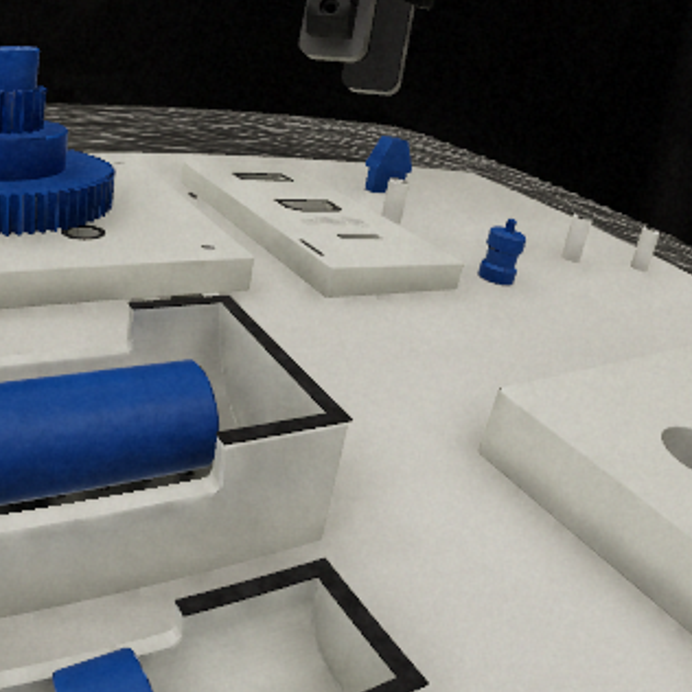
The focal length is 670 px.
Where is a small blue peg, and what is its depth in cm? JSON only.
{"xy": [502, 257], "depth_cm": 20.8}
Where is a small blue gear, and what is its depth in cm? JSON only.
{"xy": [5, 82], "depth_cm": 14.6}
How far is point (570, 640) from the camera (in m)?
0.08
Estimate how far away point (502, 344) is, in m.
0.17
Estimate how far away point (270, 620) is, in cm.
6.7
